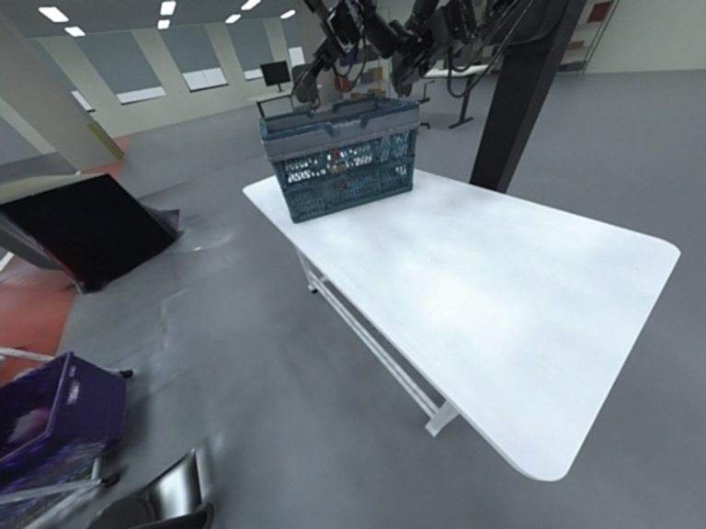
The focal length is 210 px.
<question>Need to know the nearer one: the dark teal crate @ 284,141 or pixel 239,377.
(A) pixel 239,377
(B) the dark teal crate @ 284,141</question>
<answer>(B)</answer>
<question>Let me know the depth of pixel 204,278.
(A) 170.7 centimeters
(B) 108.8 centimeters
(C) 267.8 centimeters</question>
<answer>(A)</answer>
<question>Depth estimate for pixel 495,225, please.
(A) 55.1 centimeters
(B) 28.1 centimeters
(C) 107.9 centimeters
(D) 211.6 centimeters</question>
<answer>(A)</answer>
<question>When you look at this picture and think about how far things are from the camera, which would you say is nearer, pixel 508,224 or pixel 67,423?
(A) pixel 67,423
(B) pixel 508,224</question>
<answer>(B)</answer>
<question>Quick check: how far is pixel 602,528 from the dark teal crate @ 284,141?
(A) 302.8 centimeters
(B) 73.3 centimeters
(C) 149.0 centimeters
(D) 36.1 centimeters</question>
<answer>(C)</answer>
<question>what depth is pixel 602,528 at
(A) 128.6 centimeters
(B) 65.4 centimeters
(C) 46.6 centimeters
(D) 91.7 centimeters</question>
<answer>(B)</answer>
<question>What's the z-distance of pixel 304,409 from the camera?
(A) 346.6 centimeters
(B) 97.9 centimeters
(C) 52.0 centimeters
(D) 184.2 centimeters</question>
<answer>(B)</answer>
